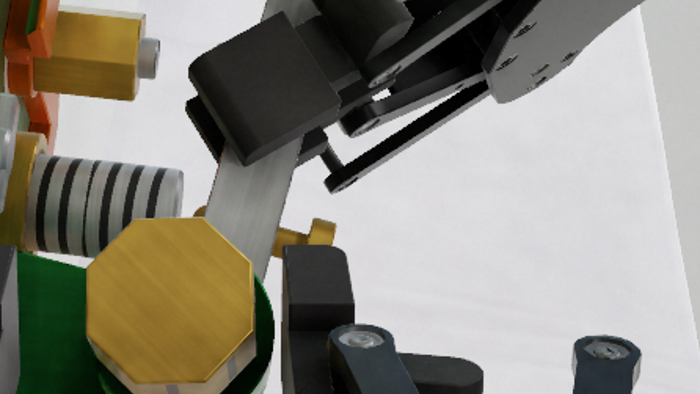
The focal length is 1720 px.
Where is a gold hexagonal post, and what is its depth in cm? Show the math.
Location: (116, 57)
Opposite edges: (92, 97), (101, 9)
Apparent span = sqrt((101 - 92)^2 + (97 - 9)^2) = 88 px
Physical span: about 1.5 cm
Distance = focal length * physical span / apparent span = 1720 * 1.5 / 88 = 29.3 cm
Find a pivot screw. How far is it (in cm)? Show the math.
Location: (151, 286)
Opposite edges: (86, 310), (255, 310)
Apparent span = 255 - 86 = 169 px
Physical span: about 2.0 cm
Distance = focal length * physical span / apparent span = 1720 * 2.0 / 169 = 20.4 cm
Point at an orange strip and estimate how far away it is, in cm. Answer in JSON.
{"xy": [32, 18], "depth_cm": 26.9}
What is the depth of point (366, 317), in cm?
84.2
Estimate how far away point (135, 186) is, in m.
0.274
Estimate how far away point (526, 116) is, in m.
0.977
